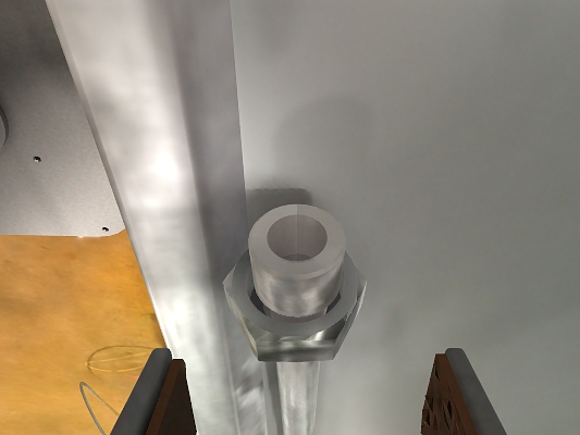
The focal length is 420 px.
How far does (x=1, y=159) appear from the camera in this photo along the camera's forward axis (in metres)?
0.726

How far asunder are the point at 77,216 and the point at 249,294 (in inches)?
30.63

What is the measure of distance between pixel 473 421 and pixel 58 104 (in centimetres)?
72.7

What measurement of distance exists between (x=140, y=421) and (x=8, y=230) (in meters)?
0.941

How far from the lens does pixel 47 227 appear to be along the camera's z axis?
0.845 m

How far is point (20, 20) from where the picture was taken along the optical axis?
0.564 m

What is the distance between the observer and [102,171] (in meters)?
0.743

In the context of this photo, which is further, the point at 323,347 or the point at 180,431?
the point at 323,347

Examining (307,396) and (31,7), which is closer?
(307,396)

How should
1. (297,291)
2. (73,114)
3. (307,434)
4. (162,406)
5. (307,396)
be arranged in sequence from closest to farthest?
(162,406) < (297,291) < (307,396) < (307,434) < (73,114)

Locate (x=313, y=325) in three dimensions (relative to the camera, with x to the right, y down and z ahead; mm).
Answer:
(8, 34, 131)

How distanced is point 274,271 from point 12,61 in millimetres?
667

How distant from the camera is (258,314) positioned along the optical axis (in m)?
0.134

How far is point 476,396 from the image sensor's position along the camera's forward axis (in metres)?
0.076

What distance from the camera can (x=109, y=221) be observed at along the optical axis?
83.2 cm

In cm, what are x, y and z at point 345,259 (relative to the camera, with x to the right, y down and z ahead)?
(2.0, 1.5, 14.8)

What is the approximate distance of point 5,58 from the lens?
0.601 metres
